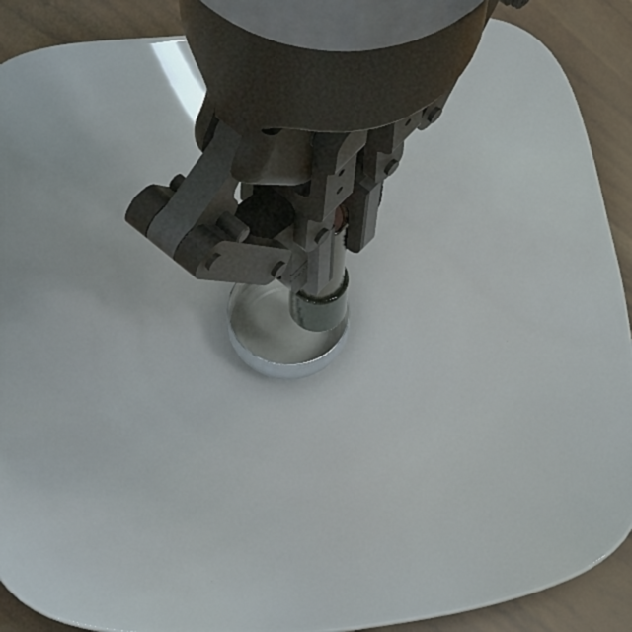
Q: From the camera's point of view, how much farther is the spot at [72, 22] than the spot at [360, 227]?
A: around 0.13 metres
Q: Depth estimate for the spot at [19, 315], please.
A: around 0.74 metres
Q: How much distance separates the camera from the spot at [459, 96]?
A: around 0.78 metres
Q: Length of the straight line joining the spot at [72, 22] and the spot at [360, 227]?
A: around 0.18 metres
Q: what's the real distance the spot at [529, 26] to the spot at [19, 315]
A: around 0.21 metres
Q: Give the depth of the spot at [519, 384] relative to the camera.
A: around 0.74 metres
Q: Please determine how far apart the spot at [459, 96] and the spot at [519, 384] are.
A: around 0.10 metres
